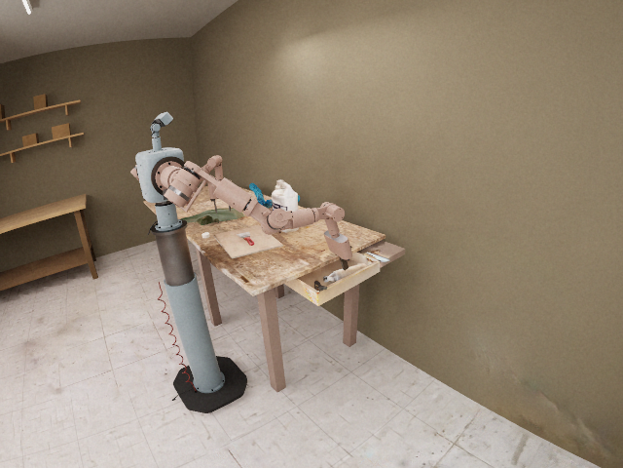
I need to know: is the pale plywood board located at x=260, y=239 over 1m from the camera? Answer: Yes.
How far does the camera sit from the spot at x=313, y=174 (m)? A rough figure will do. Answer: 2.3
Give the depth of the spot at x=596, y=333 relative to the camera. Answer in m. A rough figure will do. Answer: 1.0
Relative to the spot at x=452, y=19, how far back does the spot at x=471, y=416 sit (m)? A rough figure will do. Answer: 0.3
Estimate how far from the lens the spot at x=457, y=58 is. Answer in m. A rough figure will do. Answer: 1.2
